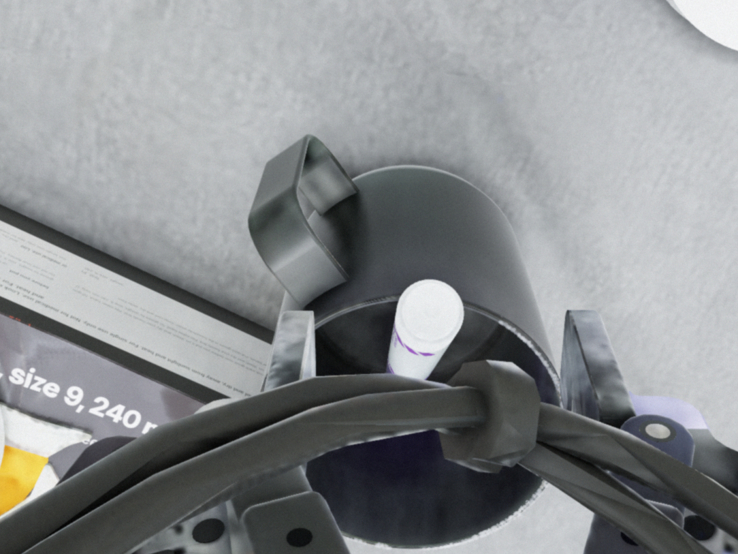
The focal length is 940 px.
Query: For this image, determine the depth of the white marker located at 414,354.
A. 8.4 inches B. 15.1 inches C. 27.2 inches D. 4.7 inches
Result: A
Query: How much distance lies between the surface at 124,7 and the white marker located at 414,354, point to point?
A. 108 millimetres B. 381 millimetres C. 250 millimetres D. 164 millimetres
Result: D
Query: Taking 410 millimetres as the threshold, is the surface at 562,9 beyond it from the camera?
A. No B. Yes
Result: A
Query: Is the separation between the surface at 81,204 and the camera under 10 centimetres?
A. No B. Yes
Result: A
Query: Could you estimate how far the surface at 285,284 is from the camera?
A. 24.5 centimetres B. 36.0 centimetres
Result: A
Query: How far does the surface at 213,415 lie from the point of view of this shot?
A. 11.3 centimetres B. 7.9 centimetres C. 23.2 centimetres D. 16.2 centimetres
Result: B
